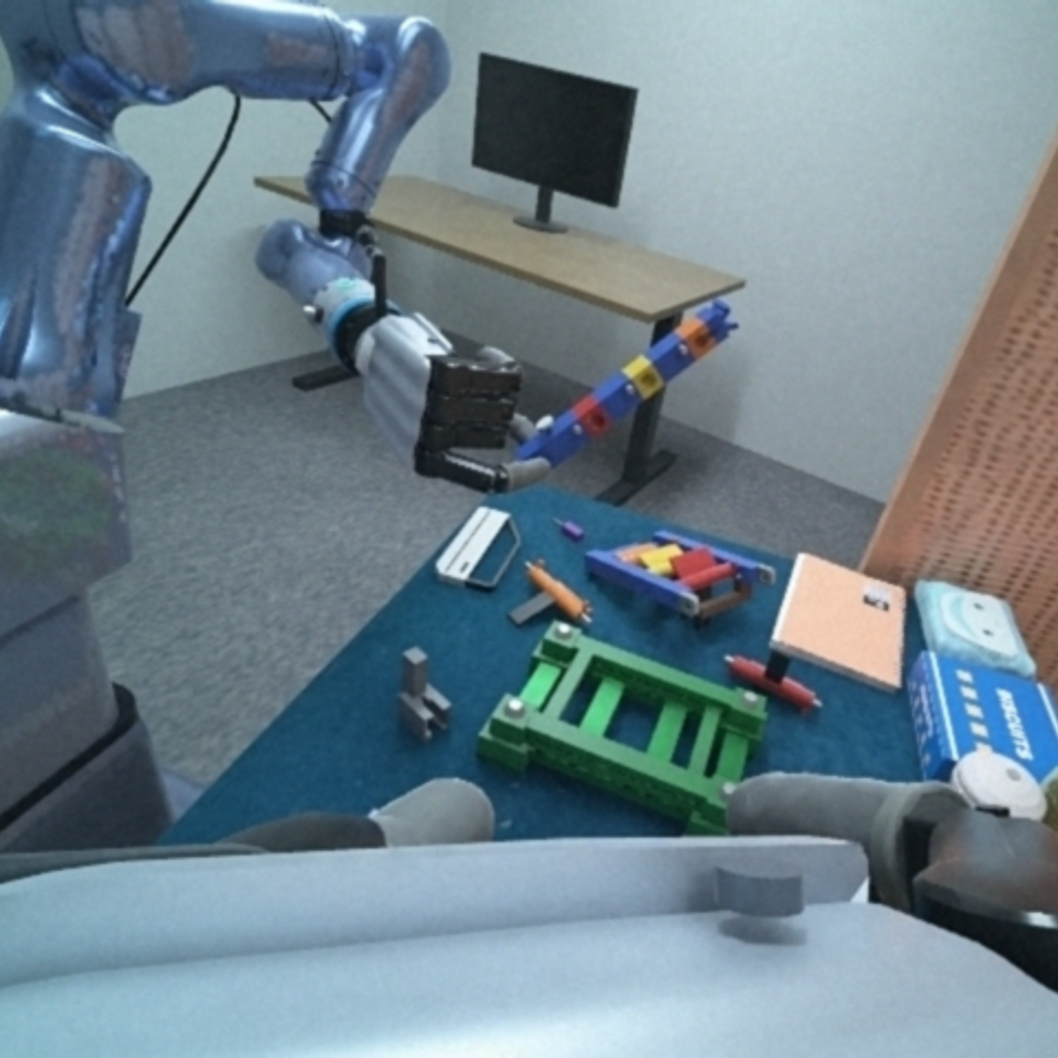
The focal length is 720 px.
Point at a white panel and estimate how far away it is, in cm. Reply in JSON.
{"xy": [463, 552], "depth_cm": 85.6}
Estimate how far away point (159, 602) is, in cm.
169.0
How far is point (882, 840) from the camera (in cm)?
10.1
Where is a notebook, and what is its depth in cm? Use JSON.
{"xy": [858, 640], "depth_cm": 85.2}
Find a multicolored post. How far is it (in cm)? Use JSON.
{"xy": [565, 441], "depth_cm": 50.7}
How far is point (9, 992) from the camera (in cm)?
3.4
